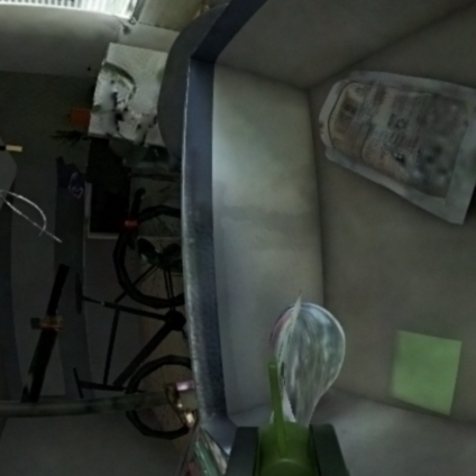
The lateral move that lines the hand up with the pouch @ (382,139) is 0.063 metres right.
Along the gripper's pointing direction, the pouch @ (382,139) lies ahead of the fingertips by 0.108 metres.
